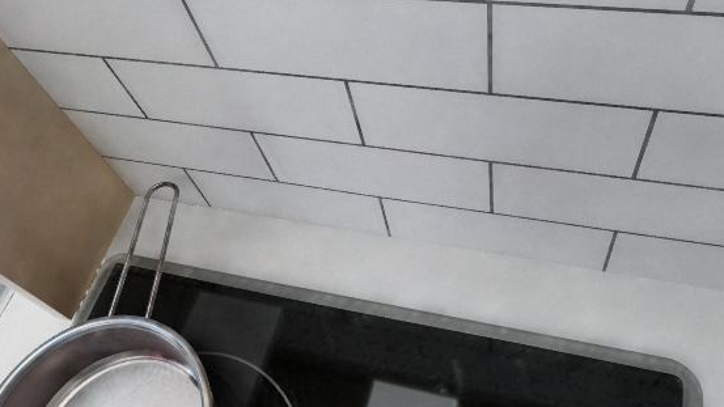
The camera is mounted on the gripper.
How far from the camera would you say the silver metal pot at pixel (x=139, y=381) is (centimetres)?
28.7 centimetres
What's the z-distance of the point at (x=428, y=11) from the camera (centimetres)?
18.0 centimetres
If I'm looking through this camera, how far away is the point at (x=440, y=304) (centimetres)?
28.8 centimetres
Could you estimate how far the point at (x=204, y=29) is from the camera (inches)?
8.4 inches
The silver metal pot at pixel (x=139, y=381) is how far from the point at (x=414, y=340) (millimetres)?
125 millimetres
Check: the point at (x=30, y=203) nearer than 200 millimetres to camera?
no
